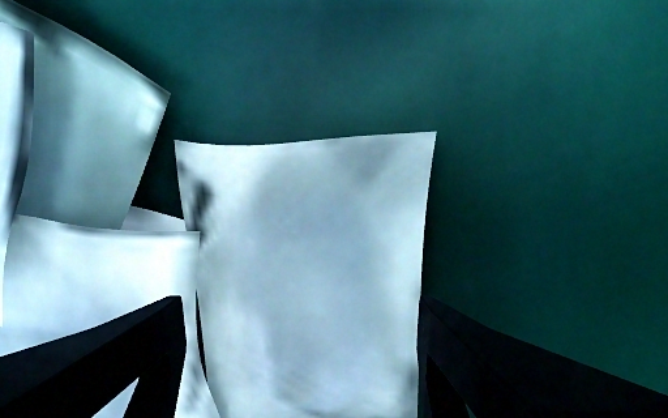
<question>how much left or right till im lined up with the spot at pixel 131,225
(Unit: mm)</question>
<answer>left: 40</answer>
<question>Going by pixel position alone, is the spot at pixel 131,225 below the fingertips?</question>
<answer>no</answer>
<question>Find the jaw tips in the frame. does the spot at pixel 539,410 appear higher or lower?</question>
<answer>lower</answer>
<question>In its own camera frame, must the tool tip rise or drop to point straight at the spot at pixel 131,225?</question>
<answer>up</answer>
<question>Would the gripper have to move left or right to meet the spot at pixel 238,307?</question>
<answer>left</answer>
